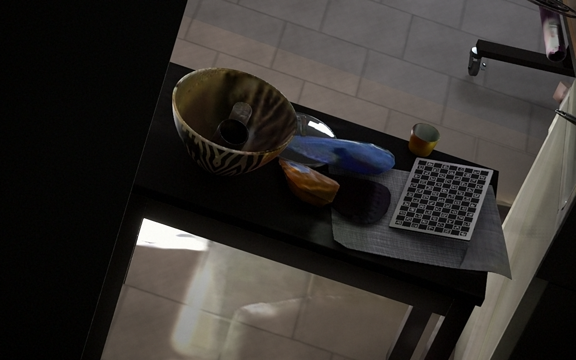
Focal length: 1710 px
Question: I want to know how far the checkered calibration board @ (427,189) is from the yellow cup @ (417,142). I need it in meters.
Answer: 0.16 metres

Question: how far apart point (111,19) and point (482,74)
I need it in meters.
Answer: 2.61 metres

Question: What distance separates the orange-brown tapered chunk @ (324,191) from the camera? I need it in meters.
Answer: 4.12 metres

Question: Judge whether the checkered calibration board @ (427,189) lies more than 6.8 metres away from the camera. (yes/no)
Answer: no

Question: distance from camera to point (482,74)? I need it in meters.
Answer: 6.11 metres

